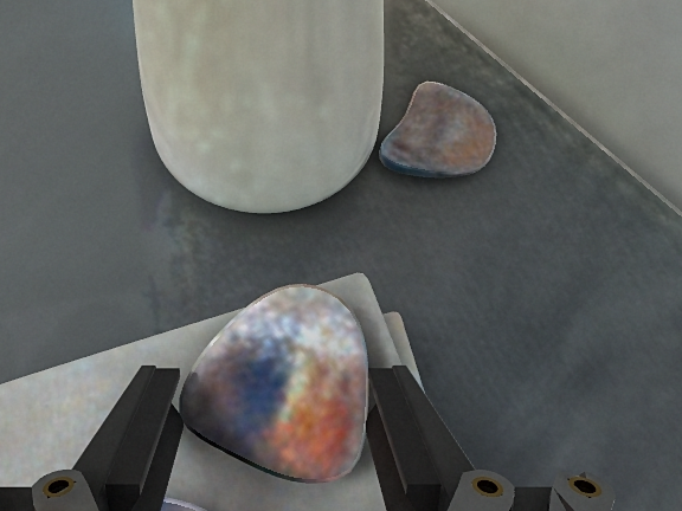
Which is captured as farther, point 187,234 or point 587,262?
point 587,262

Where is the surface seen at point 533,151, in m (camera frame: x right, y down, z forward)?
(0.104, -0.056, 0.320)

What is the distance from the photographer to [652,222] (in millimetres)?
316

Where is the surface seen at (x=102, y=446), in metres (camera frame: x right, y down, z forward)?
(-0.057, 0.046, 0.119)

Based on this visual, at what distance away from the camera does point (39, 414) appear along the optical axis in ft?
0.58

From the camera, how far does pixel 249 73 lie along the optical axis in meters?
0.19

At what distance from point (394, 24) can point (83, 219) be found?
211 millimetres

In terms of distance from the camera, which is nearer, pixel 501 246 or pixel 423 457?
pixel 423 457

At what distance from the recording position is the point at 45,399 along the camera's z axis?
0.588 feet

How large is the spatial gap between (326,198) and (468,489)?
0.669ft

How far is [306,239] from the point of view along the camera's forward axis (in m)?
0.29

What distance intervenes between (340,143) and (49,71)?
0.601ft

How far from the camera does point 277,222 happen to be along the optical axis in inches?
11.49

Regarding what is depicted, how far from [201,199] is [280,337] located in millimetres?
146

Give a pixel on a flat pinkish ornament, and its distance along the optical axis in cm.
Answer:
(435, 148), 30.9 cm

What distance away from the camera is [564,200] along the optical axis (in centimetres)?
31.4

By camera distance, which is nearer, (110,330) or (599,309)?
(110,330)

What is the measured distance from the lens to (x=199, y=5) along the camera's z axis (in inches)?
6.58

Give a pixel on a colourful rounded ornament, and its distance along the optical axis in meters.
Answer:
[315,385], 0.168 meters
